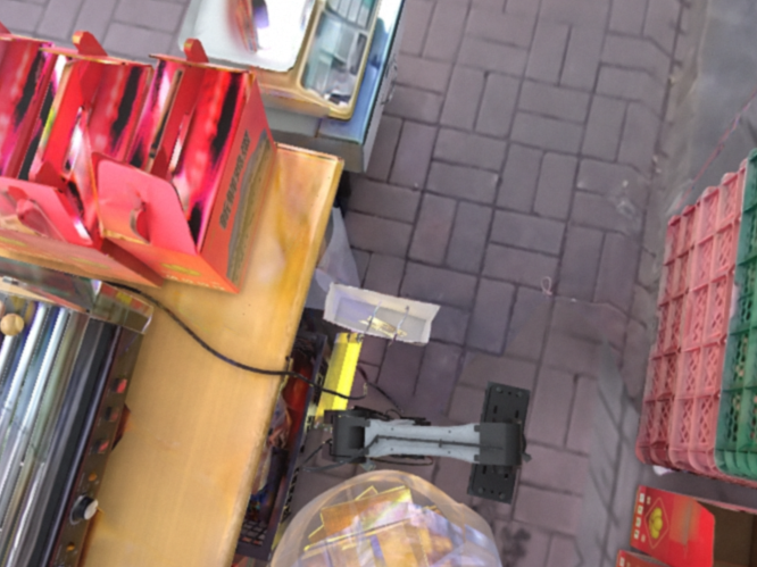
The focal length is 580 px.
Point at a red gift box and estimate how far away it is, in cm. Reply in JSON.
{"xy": [89, 109], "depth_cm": 81.4}
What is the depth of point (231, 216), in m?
0.880
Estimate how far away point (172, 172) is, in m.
0.802
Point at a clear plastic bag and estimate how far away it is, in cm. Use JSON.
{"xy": [352, 533], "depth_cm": 105.7}
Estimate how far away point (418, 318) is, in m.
1.563
